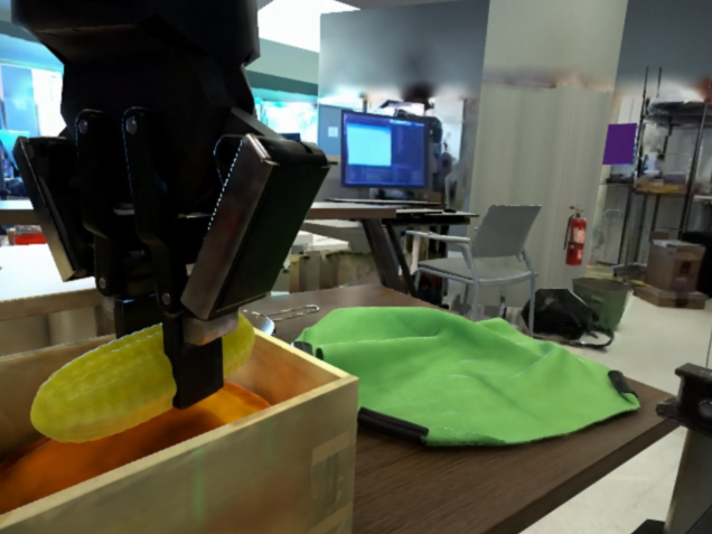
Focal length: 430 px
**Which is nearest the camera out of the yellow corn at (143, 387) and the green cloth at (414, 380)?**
The yellow corn.

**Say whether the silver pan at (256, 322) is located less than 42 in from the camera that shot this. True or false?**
True.

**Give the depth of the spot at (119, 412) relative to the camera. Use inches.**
5.6 in.

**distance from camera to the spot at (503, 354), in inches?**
16.5 in.

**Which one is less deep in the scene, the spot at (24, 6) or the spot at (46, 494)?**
The spot at (24, 6).

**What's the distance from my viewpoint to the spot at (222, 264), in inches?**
5.0 in.

